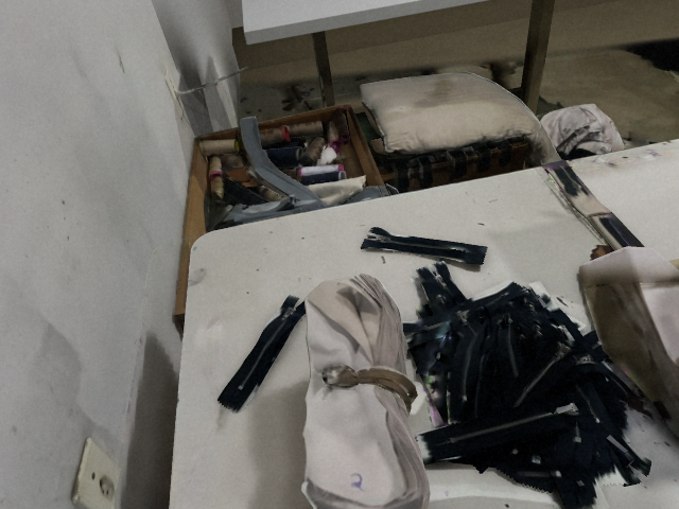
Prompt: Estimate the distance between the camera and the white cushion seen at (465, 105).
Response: The white cushion seen at (465, 105) sits about 1247 mm away.

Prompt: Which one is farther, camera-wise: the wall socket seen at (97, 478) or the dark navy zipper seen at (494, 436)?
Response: It would be the wall socket.

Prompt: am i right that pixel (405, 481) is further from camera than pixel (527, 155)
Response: no

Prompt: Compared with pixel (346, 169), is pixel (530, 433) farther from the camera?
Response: no

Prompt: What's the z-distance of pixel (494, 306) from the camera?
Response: Depth: 524 mm.

